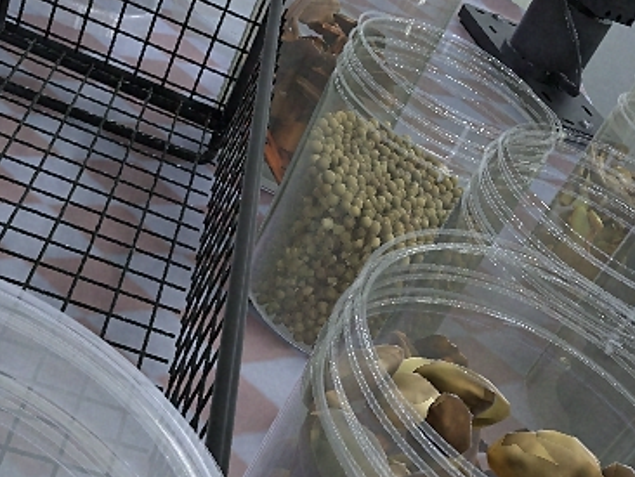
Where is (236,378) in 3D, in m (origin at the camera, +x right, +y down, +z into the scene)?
(-0.016, 0.028, 0.187)

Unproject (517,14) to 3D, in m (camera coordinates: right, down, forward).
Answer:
(0.190, -0.210, 0.916)

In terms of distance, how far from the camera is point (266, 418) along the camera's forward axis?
0.32 m

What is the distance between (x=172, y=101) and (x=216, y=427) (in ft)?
0.88

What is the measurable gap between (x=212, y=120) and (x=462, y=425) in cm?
26.7

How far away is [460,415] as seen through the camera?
18.2 cm

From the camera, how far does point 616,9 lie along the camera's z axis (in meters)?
0.70

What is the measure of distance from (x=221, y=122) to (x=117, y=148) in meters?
0.05

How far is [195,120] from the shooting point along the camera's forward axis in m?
0.43

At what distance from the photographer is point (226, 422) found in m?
0.17

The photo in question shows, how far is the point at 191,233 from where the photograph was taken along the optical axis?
1.304 ft

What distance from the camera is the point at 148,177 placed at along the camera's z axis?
1.372 feet

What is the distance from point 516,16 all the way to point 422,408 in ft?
2.59

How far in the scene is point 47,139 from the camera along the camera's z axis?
40.9cm

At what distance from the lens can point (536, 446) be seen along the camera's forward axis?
7.15 inches

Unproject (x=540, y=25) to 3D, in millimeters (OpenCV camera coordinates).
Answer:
(168, -159, 728)
